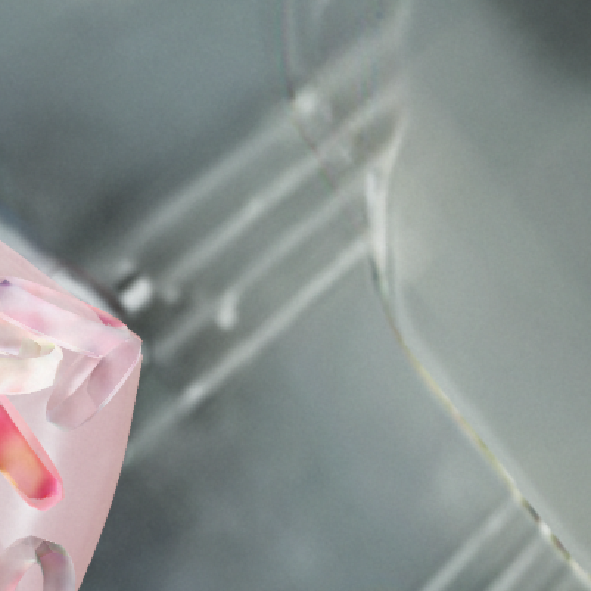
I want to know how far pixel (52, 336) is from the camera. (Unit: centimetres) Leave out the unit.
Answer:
20.5
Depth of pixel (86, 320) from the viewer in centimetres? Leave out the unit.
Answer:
20.7
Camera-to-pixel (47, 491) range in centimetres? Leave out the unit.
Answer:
20.1
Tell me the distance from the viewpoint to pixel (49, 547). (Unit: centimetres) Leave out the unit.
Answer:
19.9
